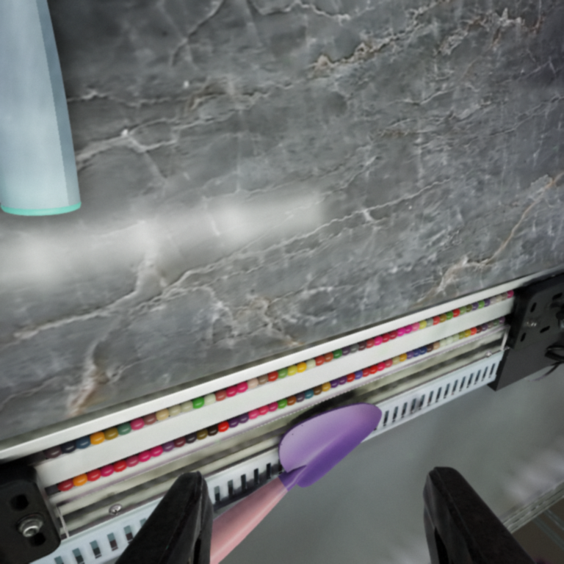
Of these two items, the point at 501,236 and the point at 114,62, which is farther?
the point at 501,236

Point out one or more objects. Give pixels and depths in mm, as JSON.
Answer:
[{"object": "purple trowel", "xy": [337, 429], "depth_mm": 344}]

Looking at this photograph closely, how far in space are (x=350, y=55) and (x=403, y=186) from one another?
0.295 feet

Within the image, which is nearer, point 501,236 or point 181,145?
point 181,145

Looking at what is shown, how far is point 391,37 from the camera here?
0.733 feet

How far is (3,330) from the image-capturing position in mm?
199

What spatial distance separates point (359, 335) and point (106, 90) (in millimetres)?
234

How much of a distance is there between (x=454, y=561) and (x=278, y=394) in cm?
24.4

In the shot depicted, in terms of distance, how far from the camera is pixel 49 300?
0.202m

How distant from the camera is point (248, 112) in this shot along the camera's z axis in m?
0.206

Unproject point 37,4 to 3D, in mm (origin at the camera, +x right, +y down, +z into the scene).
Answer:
(-79, -90, 139)

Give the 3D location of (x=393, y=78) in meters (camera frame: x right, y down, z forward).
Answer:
(0.061, -0.112, 0.235)

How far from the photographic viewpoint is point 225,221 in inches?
8.92

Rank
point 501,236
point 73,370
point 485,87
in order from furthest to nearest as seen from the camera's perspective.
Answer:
1. point 501,236
2. point 485,87
3. point 73,370

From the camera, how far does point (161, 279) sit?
0.225 metres

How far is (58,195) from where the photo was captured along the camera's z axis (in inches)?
6.14

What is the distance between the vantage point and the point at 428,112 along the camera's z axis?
0.257 meters

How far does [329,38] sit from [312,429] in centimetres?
26.7
